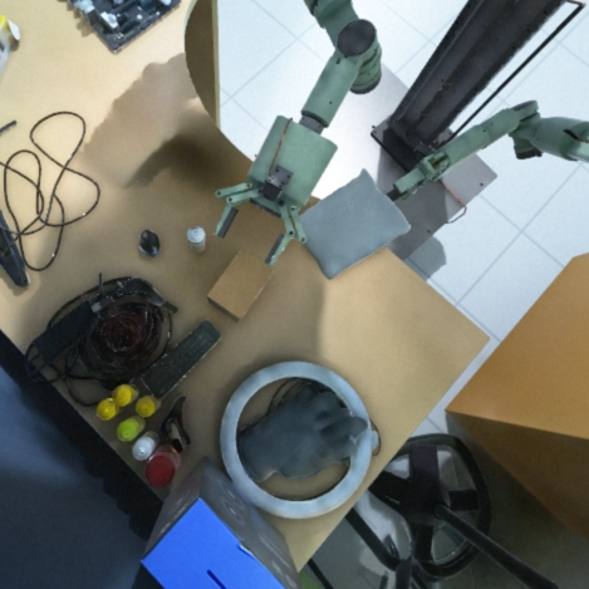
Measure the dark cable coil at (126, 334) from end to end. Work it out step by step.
True size ~ 11.8 cm
Endpoints: (95, 350), (159, 318)
Apparent size = sqrt((159 - 95)**2 + (350 - 318)**2) = 72 px
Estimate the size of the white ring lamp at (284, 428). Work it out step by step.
True size ~ 25.0 cm
Endpoints: (241, 385), (351, 495)
Apparent size = sqrt((351 - 241)**2 + (495 - 385)**2) = 156 px
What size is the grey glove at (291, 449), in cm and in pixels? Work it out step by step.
True size ~ 19.2 cm
Endpoints: (254, 480), (345, 406)
Apparent size = sqrt((345 - 254)**2 + (480 - 406)**2) = 117 px
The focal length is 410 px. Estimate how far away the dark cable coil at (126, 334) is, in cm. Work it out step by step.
Distance = focal length * true size / apparent size = 410 * 11.8 / 72 = 67.2 cm
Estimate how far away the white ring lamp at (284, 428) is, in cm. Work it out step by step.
Distance = focal length * true size / apparent size = 410 * 25.0 / 156 = 65.7 cm
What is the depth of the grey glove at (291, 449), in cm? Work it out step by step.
Distance = focal length * true size / apparent size = 410 * 19.2 / 117 = 67.3 cm
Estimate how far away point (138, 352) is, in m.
0.68
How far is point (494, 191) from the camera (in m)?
1.61
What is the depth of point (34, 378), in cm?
69.0
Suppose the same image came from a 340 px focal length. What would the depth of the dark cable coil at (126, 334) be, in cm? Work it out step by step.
Distance = focal length * true size / apparent size = 340 * 11.8 / 72 = 55.7 cm
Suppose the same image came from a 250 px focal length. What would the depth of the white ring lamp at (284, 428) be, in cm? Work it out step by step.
Distance = focal length * true size / apparent size = 250 * 25.0 / 156 = 40.1 cm
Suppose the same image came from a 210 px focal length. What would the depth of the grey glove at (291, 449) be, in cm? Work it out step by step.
Distance = focal length * true size / apparent size = 210 * 19.2 / 117 = 34.5 cm
